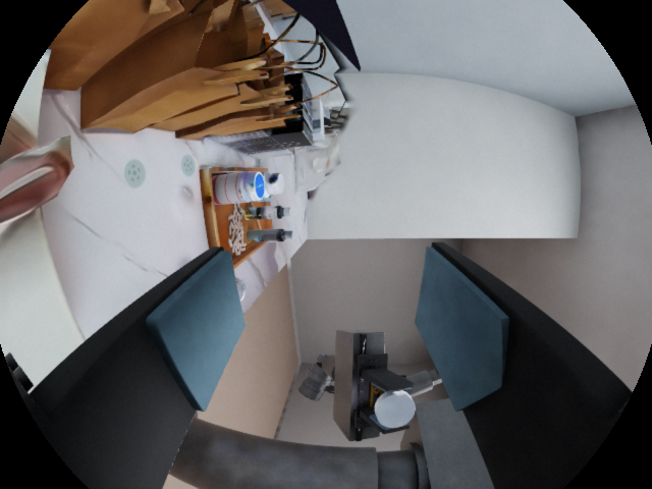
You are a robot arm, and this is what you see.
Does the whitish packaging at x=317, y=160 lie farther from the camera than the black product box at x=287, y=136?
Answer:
yes
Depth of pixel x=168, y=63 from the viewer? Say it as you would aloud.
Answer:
ten centimetres
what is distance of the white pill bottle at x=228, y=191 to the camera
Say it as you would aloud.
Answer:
thirty-five centimetres
